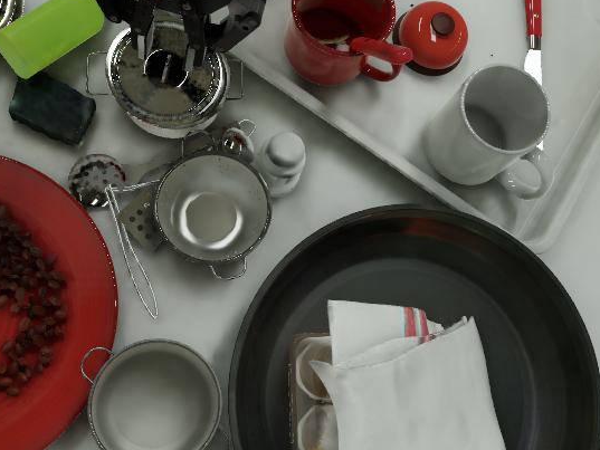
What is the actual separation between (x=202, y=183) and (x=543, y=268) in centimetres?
29.9

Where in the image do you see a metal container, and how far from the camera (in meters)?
(163, 391), 0.696 meters

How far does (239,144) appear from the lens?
729 mm

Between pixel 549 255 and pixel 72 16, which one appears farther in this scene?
pixel 549 255

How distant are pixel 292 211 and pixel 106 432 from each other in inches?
9.31

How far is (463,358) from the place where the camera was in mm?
694

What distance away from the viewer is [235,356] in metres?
0.654

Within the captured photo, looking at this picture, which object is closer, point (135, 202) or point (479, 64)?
point (135, 202)

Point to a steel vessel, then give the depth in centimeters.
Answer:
[220,211], 73.0 centimeters

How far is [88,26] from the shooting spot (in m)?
0.725

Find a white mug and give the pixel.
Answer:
(511, 113)

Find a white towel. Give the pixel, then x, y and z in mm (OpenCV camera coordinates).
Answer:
(391, 414), at (66, 137, 617)

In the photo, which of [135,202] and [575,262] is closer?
[135,202]

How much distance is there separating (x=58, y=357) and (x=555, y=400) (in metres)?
0.417

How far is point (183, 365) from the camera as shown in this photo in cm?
70.1

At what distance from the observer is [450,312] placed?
75.0cm

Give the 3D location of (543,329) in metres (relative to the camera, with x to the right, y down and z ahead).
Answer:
(0.215, 0.093, 0.745)

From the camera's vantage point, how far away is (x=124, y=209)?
2.344ft

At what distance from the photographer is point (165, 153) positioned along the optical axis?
736 millimetres

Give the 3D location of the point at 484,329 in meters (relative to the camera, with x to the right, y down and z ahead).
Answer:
(0.163, 0.093, 0.751)

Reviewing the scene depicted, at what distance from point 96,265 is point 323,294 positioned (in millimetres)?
189
